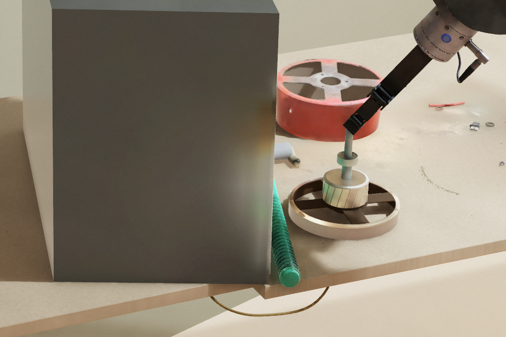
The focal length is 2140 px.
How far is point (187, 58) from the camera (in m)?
2.40
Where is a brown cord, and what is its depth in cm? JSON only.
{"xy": [284, 313], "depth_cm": 251.7}
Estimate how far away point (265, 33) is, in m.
2.39
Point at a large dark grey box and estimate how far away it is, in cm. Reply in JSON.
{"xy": [184, 104], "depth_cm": 241.7}
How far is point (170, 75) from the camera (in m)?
2.40
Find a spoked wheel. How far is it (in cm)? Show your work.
Position in the image: (342, 184)
Edge pixels: (322, 177), (386, 233)
Size in pixels = √((386 − 322)² + (233 − 177)²) = 85 px
Physical size ≈ 10.6 cm
Distance = focal length × physical size ÷ size in pixels = 2140 × 10.6 ÷ 85 = 266.9 cm
